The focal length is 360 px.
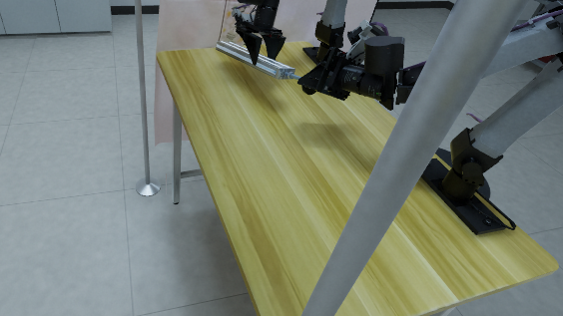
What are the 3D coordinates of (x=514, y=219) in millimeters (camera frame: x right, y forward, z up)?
(1082, 2046, -284)

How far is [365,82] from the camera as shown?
0.786 metres

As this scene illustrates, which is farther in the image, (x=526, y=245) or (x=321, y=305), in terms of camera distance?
(x=526, y=245)

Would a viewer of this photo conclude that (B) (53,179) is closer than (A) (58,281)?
No

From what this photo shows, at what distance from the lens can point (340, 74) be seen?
2.707 feet

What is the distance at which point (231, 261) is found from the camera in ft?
4.905

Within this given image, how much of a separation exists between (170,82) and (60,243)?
0.866 metres

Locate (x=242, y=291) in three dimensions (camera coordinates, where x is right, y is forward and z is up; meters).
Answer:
(-0.170, 1.417, -0.504)

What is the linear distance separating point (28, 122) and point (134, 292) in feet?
4.049

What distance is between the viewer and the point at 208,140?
89.2 centimetres

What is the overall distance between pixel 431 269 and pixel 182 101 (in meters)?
0.705

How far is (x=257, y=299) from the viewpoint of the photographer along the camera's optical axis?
626 mm

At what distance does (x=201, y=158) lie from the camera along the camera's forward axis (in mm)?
837

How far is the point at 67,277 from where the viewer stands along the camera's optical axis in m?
1.272

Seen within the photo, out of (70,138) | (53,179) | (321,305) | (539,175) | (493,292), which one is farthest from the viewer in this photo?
(539,175)

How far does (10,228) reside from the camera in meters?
1.343

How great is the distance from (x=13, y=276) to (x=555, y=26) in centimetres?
166.7
